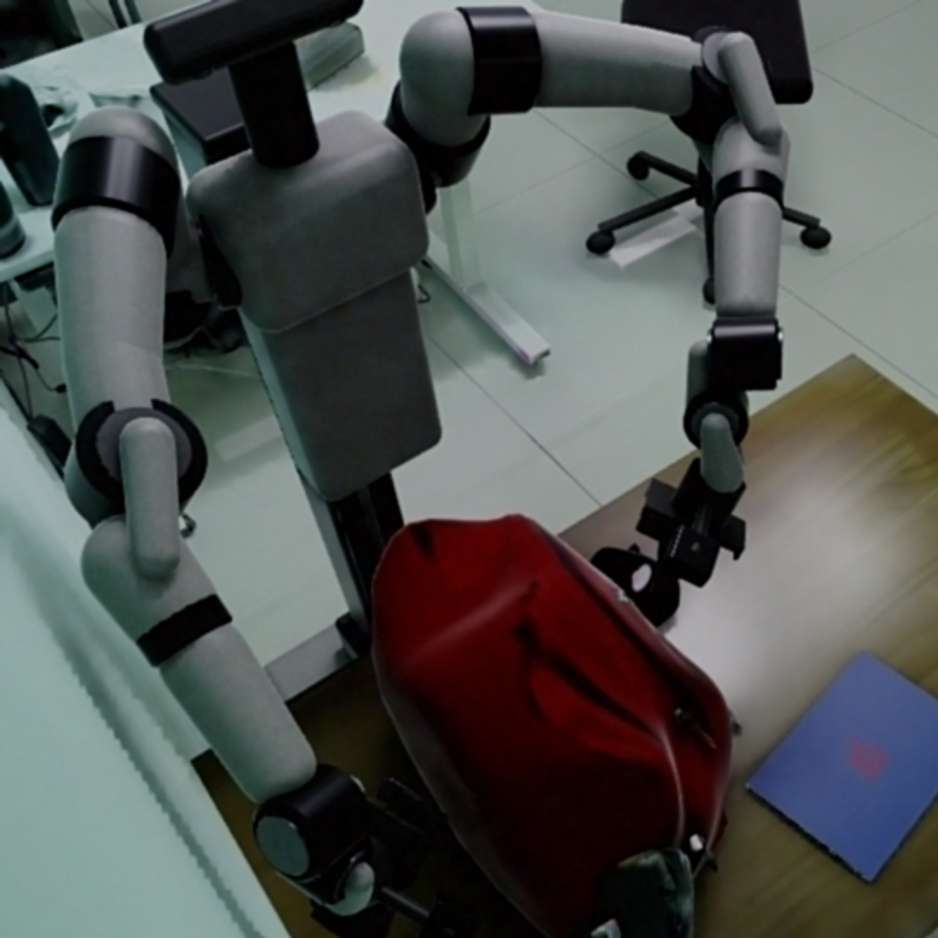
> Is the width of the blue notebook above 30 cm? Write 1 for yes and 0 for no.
0
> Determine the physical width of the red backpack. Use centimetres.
27.0 cm
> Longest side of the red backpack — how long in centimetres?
41.2 cm
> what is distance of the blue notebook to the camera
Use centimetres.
105.1 cm
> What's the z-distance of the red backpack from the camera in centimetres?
83.5 cm
